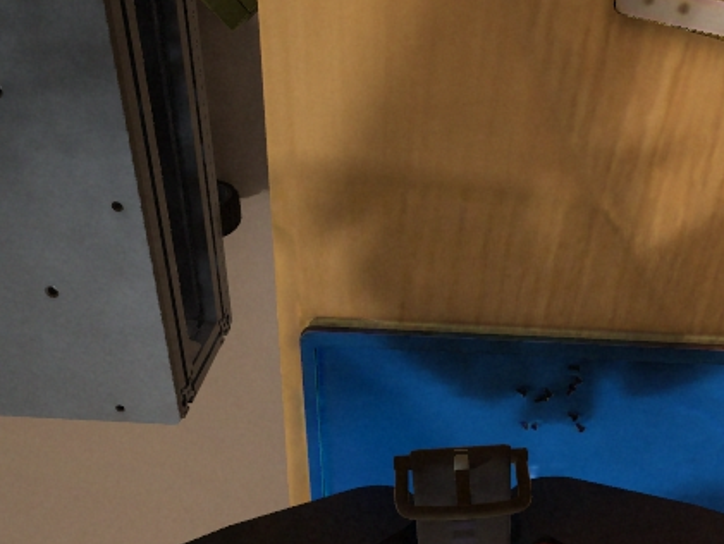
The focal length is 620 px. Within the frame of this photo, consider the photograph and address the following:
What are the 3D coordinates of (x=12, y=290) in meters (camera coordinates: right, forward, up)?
(-0.317, 0.636, -0.016)

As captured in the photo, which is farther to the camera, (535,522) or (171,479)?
(171,479)

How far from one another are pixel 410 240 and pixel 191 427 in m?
1.207

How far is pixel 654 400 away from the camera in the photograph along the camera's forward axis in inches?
7.11

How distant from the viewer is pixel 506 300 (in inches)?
6.75

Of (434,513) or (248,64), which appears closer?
(434,513)

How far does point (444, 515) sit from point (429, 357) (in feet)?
0.220

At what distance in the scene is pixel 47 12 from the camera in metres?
0.498

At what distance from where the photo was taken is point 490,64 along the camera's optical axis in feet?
0.458

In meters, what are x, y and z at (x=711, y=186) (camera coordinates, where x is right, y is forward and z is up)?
(0.089, 0.147, 0.022)

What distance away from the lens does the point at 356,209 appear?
16.3 cm

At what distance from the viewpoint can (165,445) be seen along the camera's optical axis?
131.4 centimetres

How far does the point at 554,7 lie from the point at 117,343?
60.6 centimetres

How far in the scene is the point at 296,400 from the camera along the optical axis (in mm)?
199

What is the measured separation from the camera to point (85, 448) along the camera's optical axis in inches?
52.80

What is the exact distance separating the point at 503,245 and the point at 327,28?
0.226 feet

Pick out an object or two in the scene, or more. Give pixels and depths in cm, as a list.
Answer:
- black strap [468,508]: 11.8 cm

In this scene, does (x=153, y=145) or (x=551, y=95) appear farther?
(x=153, y=145)
